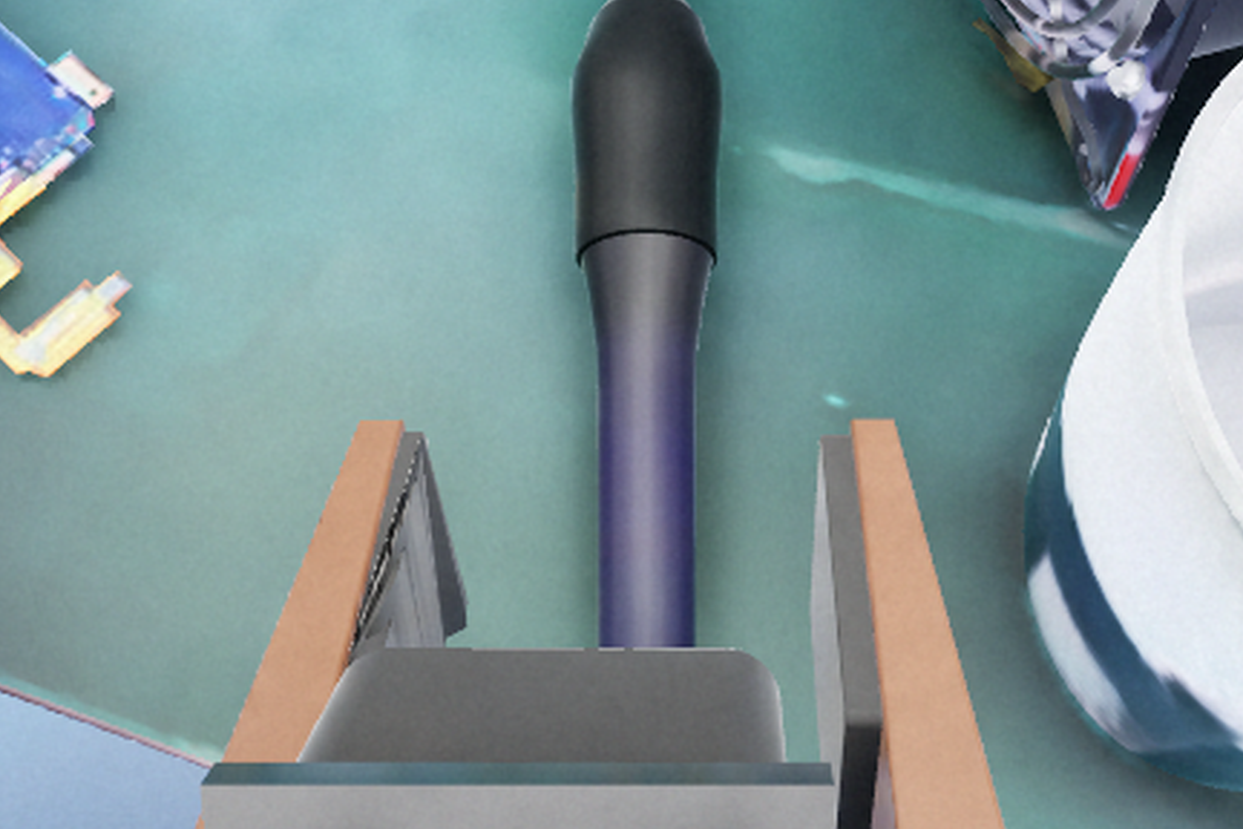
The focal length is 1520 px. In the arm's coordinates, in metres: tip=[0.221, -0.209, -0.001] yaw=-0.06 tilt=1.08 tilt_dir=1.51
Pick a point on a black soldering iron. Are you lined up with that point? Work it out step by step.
Black soldering iron: pixel (668, 122)
Where the gripper would land, going straight down: (649, 642)
Gap right in the image ≈ 0.002 m
Gap up in the image ≈ 0.076 m
Image right, in the arm's axes = (cos(yaw), sin(yaw)) = (cos(-0.06), sin(-0.06)) = (0.998, -0.060)
Image up, in the arm's axes = (-sin(yaw), cos(yaw)) = (0.060, 0.998)
Move = gap right · image right + gap up · image up = 0.002 · (0.998, -0.060) + 0.076 · (0.060, 0.998) = (0.007, 0.076) m
Target = tip + move = (0.221, -0.209) + (0.007, 0.076) = (0.228, -0.133) m
Length of the move = √(0.007² + 0.076²) = 0.076 m
Lined up (within 0.02 m)? 0.076 ≥ 0.02, so no
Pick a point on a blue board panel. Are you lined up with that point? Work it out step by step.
Blue board panel: pixel (10, 156)
Where the gripper would land, going straight down: (649, 642)
Gap right in the image ≈ -0.105 m
Gap up in the image ≈ 0.083 m
Image right, in the arm's axes = (cos(yaw), sin(yaw)) = (cos(-0.06), sin(-0.06)) = (0.998, -0.060)
Image up, in the arm's axes = (-sin(yaw), cos(yaw)) = (0.060, 0.998)
Move = gap right · image right + gap up · image up = -0.105 · (0.998, -0.060) + 0.083 · (0.060, 0.998) = (-0.100, 0.089) m
Target = tip + move = (0.221, -0.209) + (-0.100, 0.089) = (0.121, -0.120) m
Length of the move = √((-0.100)² + 0.089²) = 0.134 m
Lined up (within 0.02 m)? 0.134 ≥ 0.02, so no
